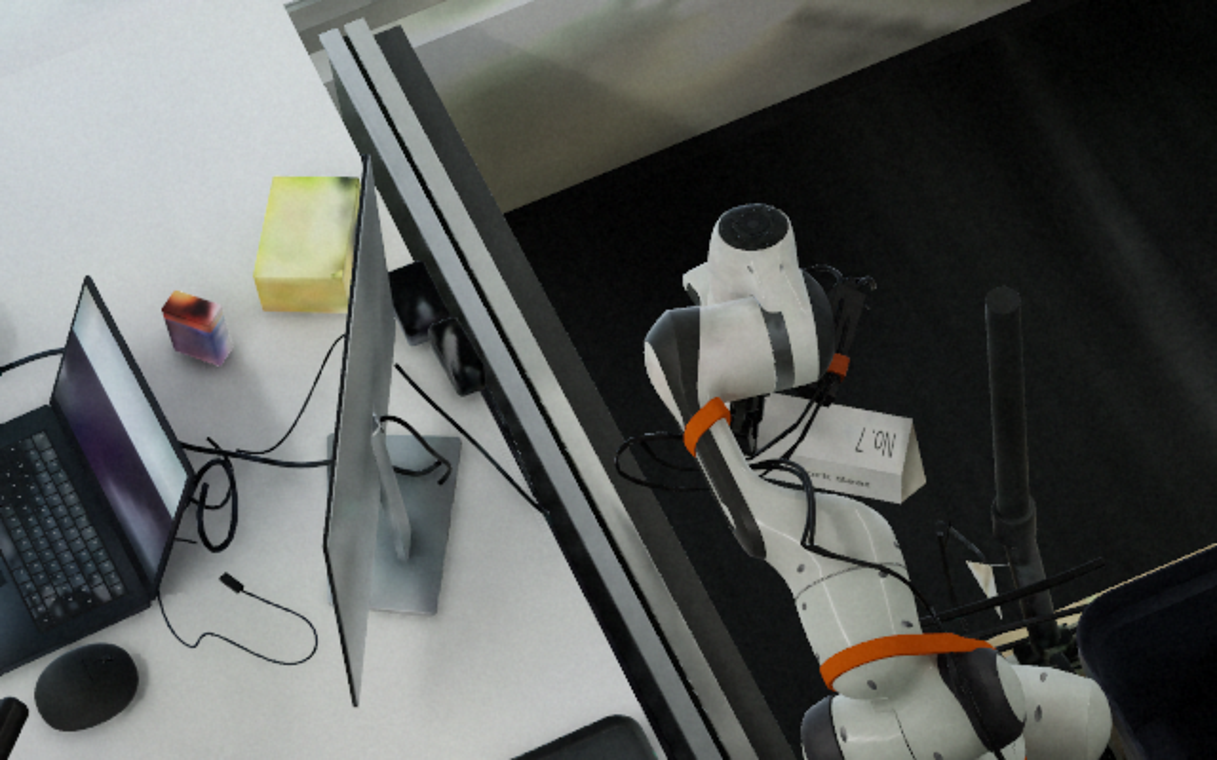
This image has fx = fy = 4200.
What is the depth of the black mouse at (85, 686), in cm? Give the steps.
True size ≈ 12.4 cm
Edges: (38, 710), (134, 662)
Size in the image = √((134 − 38)² + (710 − 662)²) = 107 px
Distance from the camera = focal length × true size ÷ size in the image = 4200 × 12.4 ÷ 107 = 486.7 cm
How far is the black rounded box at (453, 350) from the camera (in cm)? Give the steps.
True size ≈ 9.6 cm
Edges: (438, 323), (477, 391)
Size in the image = √((477 − 438)² + (391 − 323)²) = 78 px
Distance from the camera = focal length × true size ÷ size in the image = 4200 × 9.6 ÷ 78 = 516.9 cm
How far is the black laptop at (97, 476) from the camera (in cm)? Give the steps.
True size ≈ 40.5 cm
Edges: (97, 288), (97, 630)
Size in the image = 630 − 288 = 342 px
Distance from the camera = focal length × true size ÷ size in the image = 4200 × 40.5 ÷ 342 = 497.4 cm
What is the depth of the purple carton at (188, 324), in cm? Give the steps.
True size ≈ 9.1 cm
Edges: (163, 315), (231, 339)
Size in the image = √((231 − 163)² + (339 − 315)²) = 72 px
Distance from the camera = focal length × true size ÷ size in the image = 4200 × 9.1 ÷ 72 = 530.8 cm
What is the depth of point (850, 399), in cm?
596.5
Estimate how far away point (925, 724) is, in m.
3.97
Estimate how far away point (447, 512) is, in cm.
500.4
